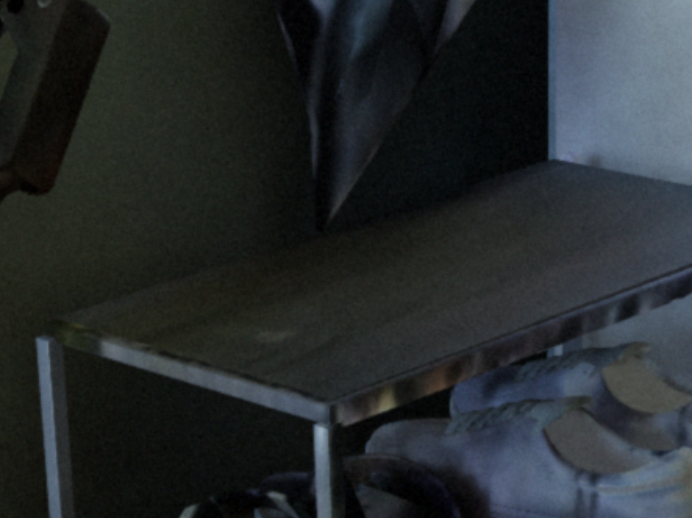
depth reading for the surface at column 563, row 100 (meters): 2.44
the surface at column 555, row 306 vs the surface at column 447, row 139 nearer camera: surface at column 555, row 306
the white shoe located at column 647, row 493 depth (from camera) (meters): 2.01
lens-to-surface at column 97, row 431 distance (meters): 2.12
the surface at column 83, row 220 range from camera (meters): 2.07
